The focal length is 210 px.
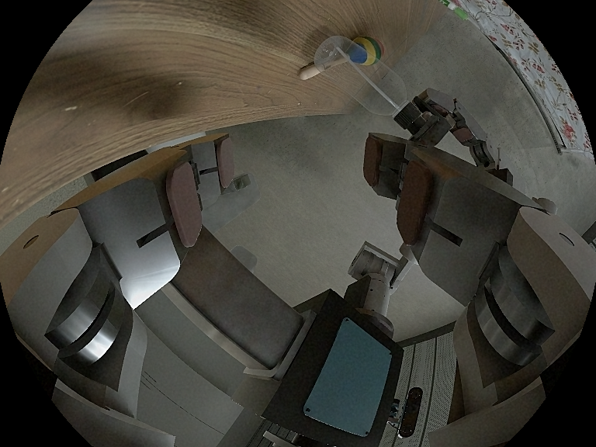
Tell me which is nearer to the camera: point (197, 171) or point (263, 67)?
point (197, 171)

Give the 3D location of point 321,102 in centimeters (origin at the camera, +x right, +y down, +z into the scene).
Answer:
(5.7, -29.1, 44.2)

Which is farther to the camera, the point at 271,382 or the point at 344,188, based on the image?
the point at 344,188

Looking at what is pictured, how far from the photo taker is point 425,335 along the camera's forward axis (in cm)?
129.0

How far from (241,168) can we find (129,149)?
121.4cm

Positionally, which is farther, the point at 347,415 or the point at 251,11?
the point at 347,415

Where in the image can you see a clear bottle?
(337, 56)

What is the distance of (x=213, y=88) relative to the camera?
0.536ft

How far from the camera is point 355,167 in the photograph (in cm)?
99.3

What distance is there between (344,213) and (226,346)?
0.958 metres

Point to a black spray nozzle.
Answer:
(433, 123)

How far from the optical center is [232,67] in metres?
0.158

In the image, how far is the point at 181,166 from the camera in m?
0.062

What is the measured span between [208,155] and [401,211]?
0.326ft

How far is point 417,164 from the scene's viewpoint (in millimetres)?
62

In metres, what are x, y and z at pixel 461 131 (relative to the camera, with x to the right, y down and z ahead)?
(0.225, -0.127, 0.207)

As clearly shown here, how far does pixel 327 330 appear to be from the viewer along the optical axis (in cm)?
35.0

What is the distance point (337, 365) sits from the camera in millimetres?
309

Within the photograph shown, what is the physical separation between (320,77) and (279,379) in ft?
1.698
